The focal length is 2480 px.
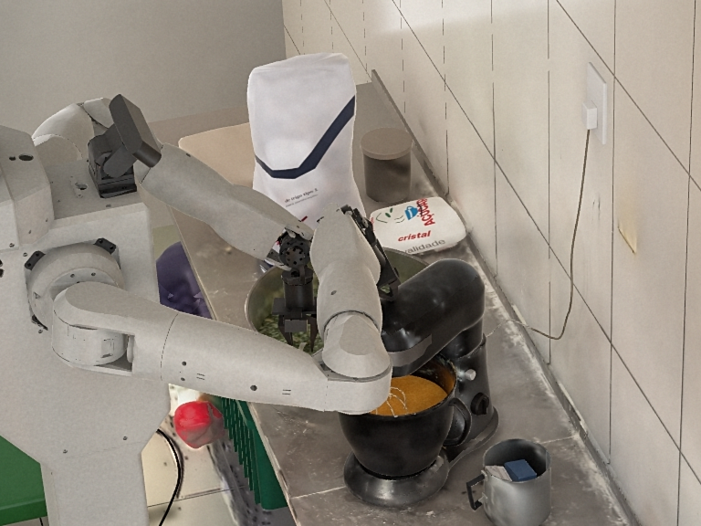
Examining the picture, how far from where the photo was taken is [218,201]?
4653 mm

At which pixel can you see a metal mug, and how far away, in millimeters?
(518,506), 4423 millimeters

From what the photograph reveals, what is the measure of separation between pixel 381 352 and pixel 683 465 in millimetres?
610

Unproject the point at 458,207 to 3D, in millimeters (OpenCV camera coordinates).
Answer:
(230, -117, 5273)

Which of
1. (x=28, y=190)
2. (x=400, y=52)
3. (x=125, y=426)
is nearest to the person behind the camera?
(x=28, y=190)

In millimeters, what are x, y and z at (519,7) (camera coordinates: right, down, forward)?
(310, -467, 4541)

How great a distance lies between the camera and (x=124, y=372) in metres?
3.88

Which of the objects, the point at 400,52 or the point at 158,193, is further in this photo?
the point at 400,52

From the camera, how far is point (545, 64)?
175.38 inches

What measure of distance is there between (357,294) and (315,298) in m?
0.81

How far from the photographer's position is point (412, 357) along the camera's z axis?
4.38 meters

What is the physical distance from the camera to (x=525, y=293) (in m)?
4.89

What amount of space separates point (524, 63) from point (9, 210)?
45.63 inches

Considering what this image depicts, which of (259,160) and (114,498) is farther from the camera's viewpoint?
(259,160)

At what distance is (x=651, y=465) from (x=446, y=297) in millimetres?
475

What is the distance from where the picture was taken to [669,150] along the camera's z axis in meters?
3.90

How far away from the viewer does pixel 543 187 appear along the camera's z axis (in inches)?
181.86

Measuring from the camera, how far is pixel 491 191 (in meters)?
4.99
